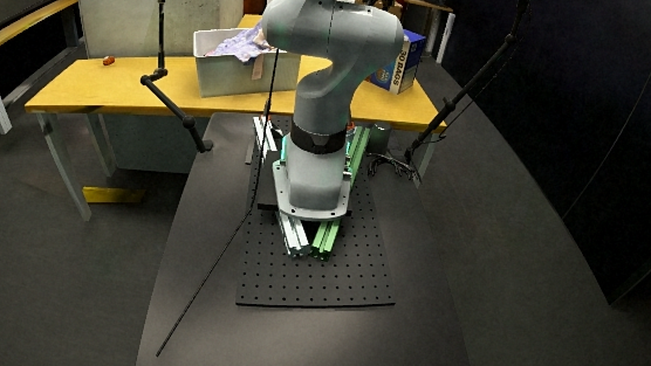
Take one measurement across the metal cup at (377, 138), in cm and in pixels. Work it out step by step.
Actual size ≈ 9.5 cm
Edges: (375, 152), (382, 120)
Apparent size = sqrt((382 - 375)^2 + (152 - 120)^2) = 33 px
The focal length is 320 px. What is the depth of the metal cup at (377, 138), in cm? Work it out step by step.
Depth = focal length * actual size / apparent size = 320 * 9.5 / 33 = 92.1 cm
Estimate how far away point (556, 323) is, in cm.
118.5
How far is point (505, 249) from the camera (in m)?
1.579
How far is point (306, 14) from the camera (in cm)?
49.0
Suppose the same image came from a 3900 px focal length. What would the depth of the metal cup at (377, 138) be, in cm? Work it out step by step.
Depth = focal length * actual size / apparent size = 3900 * 9.5 / 33 = 1122.7 cm
